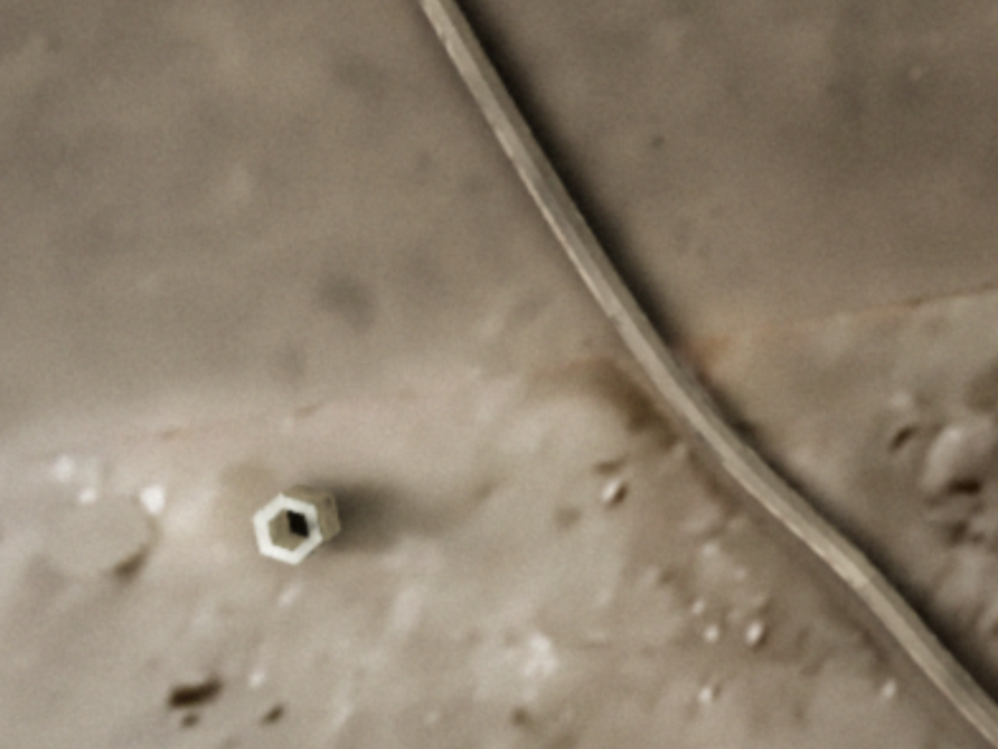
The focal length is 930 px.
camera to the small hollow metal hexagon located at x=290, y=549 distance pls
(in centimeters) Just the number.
29.2
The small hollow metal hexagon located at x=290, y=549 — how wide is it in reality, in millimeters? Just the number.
28
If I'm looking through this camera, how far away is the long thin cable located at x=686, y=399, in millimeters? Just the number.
305
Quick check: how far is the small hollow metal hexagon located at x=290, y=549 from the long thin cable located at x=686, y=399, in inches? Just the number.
5.3
